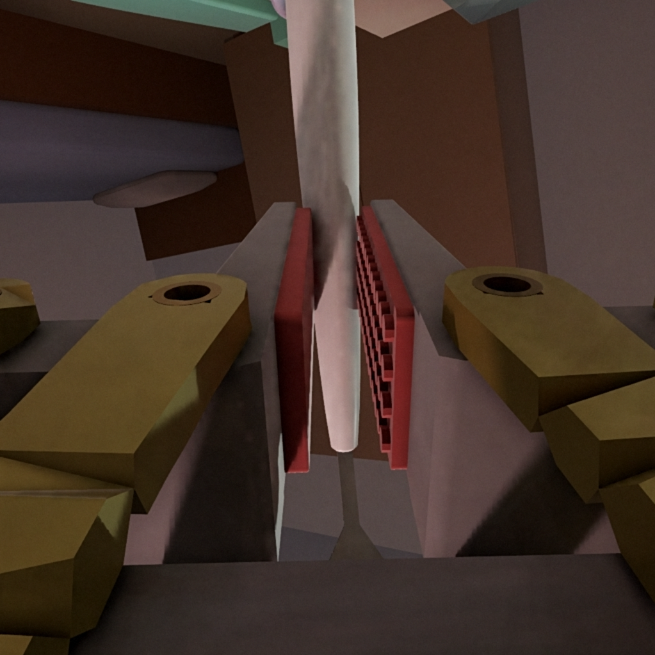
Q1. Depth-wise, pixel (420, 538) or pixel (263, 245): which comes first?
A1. pixel (420, 538)

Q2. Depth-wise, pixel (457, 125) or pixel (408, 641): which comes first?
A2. pixel (408, 641)

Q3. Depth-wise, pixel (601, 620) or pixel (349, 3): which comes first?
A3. pixel (601, 620)

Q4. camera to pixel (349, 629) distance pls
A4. 0.023 meters

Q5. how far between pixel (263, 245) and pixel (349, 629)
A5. 0.061 meters

